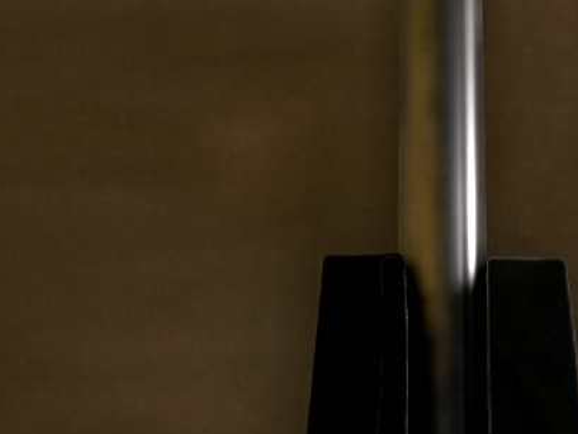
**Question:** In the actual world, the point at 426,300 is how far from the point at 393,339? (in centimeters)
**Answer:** 0.8 centimeters

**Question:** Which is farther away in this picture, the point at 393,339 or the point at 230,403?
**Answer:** the point at 230,403

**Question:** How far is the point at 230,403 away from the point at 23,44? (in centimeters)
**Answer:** 5.1 centimeters

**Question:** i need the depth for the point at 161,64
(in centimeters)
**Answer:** 15.4 centimeters

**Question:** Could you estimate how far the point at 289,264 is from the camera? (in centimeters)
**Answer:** 14.4 centimeters

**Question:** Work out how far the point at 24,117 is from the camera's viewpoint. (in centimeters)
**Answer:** 15.4 centimeters

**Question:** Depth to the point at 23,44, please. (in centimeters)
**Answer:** 15.7 centimeters

